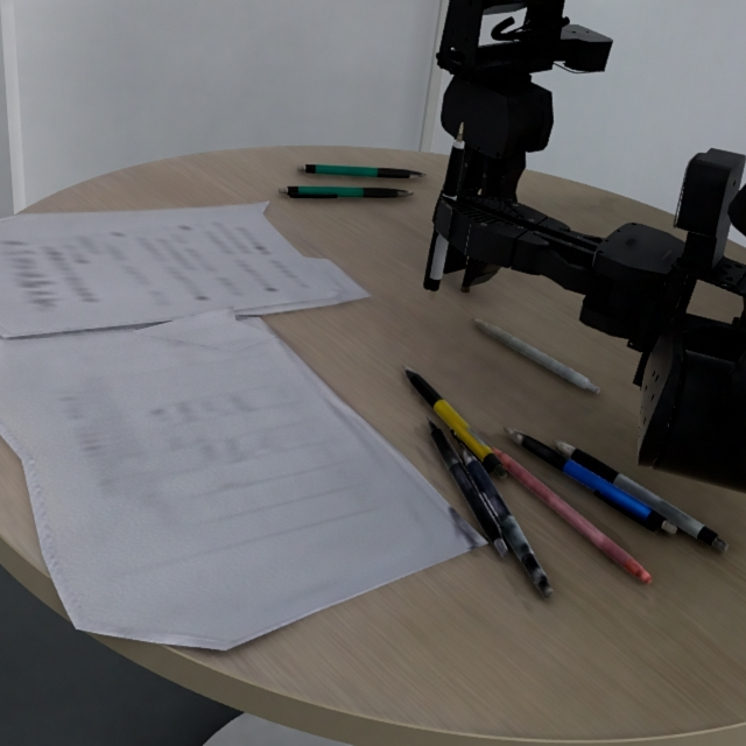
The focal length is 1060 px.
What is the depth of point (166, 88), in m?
1.645
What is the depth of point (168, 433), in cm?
72.8
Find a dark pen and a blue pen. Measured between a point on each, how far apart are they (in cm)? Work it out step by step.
Dark pen: pixel (499, 505), depth: about 70.6 cm
Blue pen: pixel (605, 490), depth: about 74.5 cm
Offset across the image: about 7.6 cm
Depth offset = 74.5 - 70.6 = 3.9 cm
Distance = sqrt(offset across the image^2 + depth offset^2) = sqrt(7.6^2 + 3.9^2) = 8.5 cm
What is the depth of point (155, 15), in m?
1.584
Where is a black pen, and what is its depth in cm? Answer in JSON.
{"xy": [466, 484], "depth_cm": 72.2}
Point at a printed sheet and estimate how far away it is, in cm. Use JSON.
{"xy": [0, 279], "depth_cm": 85.8}
